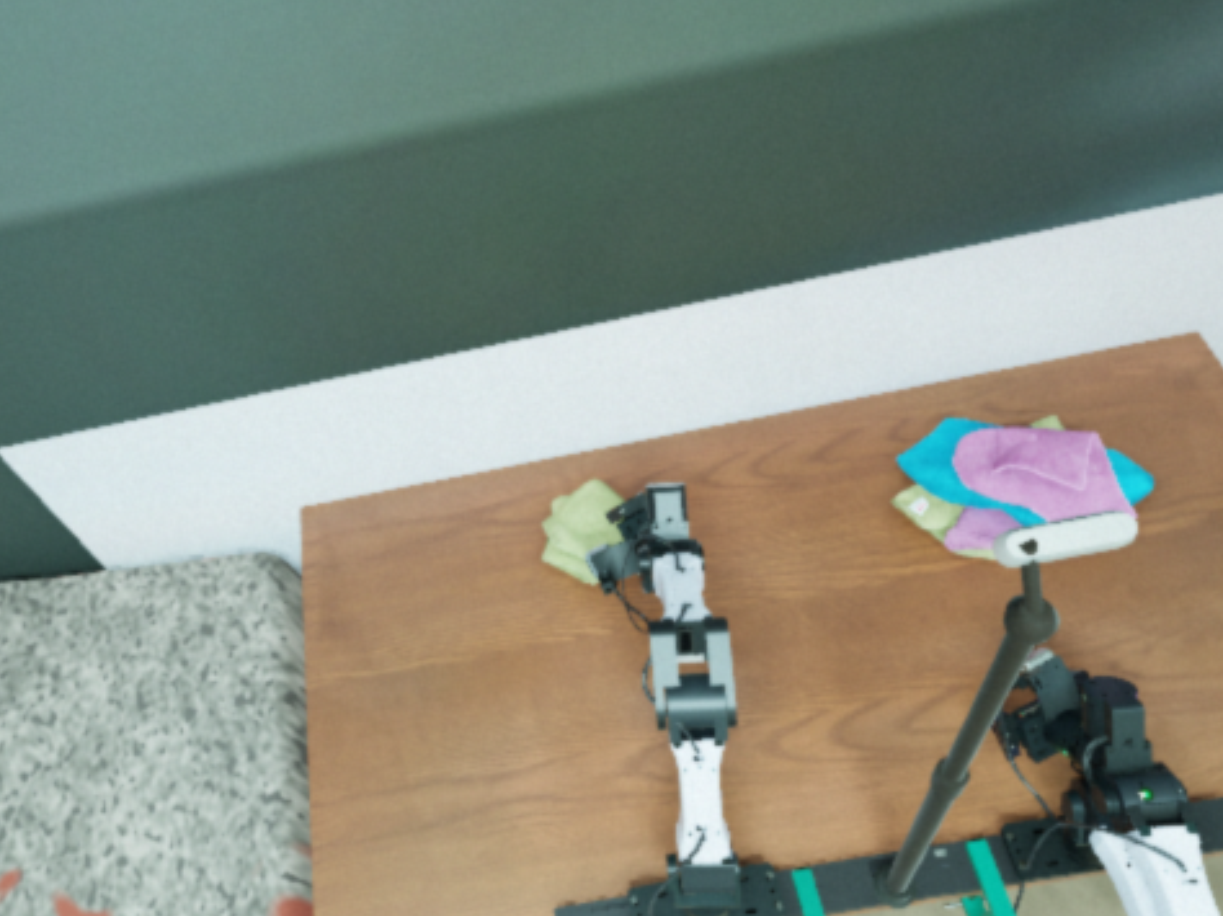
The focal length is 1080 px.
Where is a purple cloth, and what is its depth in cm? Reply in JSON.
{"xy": [1074, 463], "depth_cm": 167.3}
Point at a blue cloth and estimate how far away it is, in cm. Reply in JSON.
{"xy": [937, 458], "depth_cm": 177.2}
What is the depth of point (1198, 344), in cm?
184.2
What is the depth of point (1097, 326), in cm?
181.7
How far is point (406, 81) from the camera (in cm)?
127.6
